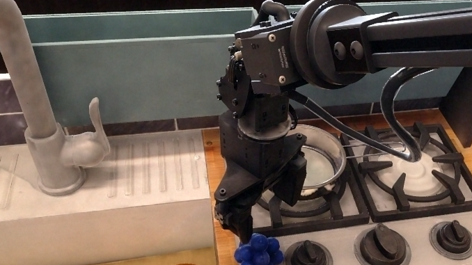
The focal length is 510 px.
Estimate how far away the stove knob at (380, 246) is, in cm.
49.9
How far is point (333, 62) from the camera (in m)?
0.267
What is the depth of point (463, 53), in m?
0.198
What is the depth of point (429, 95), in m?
0.655
